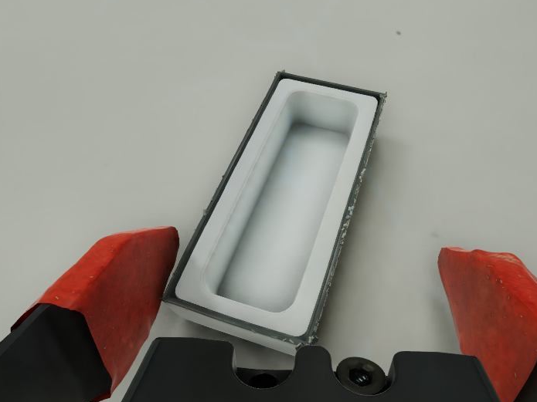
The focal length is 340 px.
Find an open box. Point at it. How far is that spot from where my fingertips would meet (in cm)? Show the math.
Where the fingertips would meet: at (307, 241), depth ≈ 11.4 cm
Open box: at (323, 132), depth ≈ 15.2 cm
Forward = object depth - fingertip depth = 15.2 - 11.4 = 3.8 cm
Right of the fingertips ≈ 0.9 cm
Down from the fingertips ≈ -5.0 cm
Distance = √(forward² + right² + down²) = √(3.8² + 0.9² + (-5.0)²) = 6.3 cm
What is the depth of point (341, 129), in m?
0.150
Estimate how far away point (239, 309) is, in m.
0.100
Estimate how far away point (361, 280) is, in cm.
12.7
